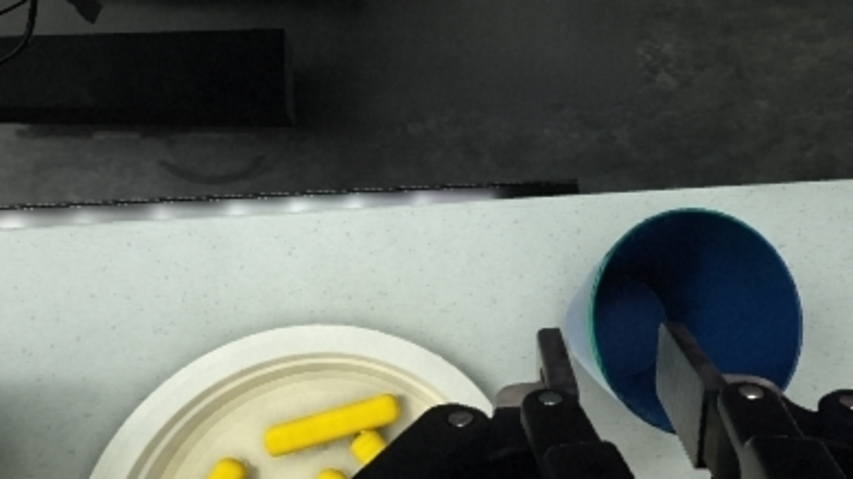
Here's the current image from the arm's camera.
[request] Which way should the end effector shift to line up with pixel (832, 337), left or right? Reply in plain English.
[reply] Right.
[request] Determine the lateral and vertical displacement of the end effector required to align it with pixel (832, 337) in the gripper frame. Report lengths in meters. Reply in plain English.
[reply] Move the gripper 0.14 meters to the right and 0.05 meters down.
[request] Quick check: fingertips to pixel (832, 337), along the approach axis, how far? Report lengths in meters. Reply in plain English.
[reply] About 0.13 meters along the axis.
